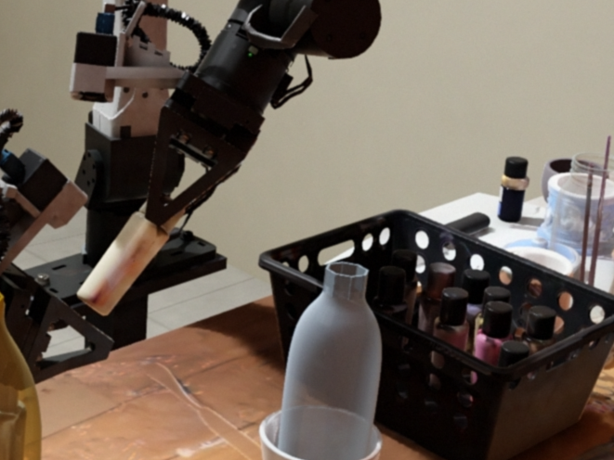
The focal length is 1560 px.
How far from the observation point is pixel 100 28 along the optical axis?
3.657 feet

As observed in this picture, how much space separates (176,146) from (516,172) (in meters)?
0.59

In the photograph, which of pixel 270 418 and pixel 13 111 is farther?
pixel 270 418

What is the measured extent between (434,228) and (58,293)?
1.116 ft

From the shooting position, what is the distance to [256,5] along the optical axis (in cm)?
110.9

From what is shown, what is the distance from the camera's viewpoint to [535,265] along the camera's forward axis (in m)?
1.32

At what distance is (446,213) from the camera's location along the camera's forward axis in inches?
65.56

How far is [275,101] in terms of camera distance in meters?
1.13

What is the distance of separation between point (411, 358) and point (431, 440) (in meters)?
0.07

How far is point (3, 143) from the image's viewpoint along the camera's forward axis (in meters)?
0.98

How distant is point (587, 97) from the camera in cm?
274.0

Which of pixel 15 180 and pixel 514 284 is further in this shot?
pixel 514 284

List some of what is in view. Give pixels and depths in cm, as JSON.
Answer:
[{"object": "translucent grey bottle", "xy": [333, 404], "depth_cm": 102.6}]

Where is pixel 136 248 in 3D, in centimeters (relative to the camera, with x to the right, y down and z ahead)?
(-12.0, 1.3, 109.4)

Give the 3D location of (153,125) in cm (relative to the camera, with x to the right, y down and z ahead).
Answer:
(-13.6, -9.3, 138.4)

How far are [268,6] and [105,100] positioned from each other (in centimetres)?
13.9

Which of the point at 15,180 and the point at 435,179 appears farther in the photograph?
the point at 435,179

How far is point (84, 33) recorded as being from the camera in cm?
110.5
